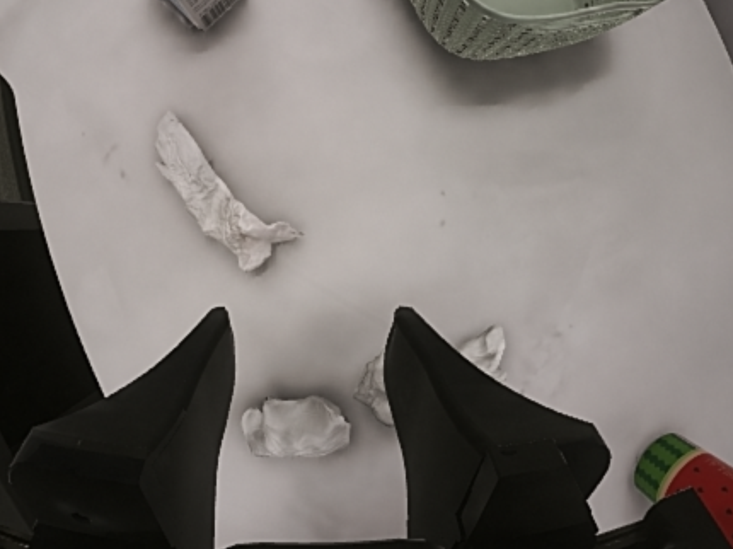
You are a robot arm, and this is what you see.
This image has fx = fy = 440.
Is the green basket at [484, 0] left or right of the robot hand?
right
Is the point at [152, 106] left or right of the robot hand?
left
Is the point at [294, 26] left or right of the robot hand?
left
Is the point at [631, 237] left or right of the robot hand?
right
find the forward offset of the green basket from the fingertips along the approach axis
Use cm.
18.5
